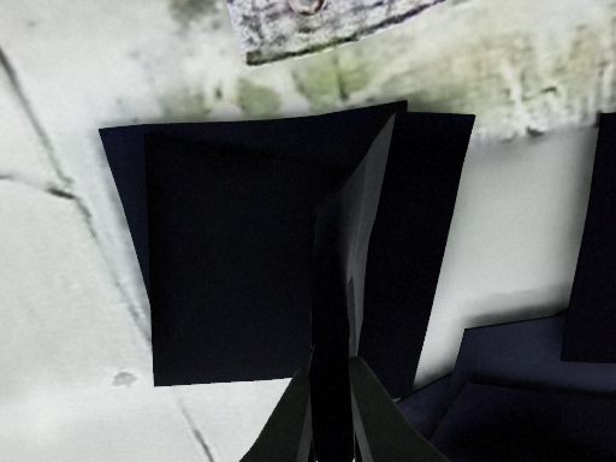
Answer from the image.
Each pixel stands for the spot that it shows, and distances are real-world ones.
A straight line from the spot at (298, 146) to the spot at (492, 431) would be 7 inches long.
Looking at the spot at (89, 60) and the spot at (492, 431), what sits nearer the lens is the spot at (89, 60).
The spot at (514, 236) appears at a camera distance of 8 inches.
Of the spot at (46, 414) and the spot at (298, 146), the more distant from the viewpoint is the spot at (46, 414).
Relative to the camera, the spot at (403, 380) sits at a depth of 8 inches.
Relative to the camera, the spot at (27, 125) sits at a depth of 7 inches.
